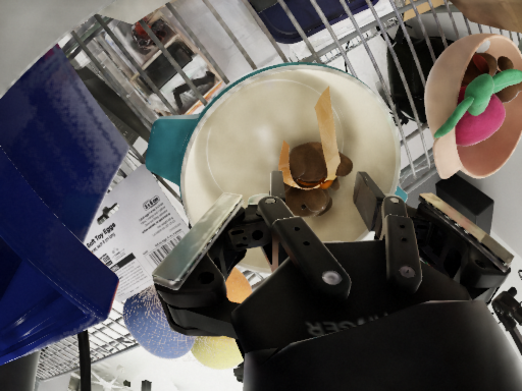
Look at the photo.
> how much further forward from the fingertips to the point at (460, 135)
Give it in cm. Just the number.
1.5
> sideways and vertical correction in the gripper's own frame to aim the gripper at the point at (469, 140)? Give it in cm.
12.6 right / 3.5 up
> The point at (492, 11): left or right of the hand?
right
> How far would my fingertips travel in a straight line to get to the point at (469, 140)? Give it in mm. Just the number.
132
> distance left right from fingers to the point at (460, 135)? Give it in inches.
4.5 right
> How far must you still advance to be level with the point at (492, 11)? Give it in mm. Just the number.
19
